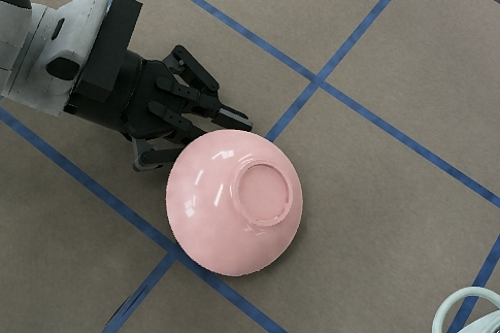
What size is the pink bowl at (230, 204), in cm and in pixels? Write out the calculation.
Physical size ≈ 12.5 cm
Opposite edges: (182, 150), (283, 251)
Size in pixels = √((283 − 182)² + (251 − 150)²) = 143 px
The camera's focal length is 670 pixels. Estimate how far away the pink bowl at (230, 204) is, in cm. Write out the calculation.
Depth = focal length × physical size / size in pixels = 670 × 12.5 / 143 = 58.6 cm
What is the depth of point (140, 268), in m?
0.60
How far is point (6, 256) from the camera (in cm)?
59.7
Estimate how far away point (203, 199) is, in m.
0.56
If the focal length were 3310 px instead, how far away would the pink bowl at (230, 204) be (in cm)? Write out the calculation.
Depth = focal length × physical size / size in pixels = 3310 × 12.5 / 143 = 289.3 cm
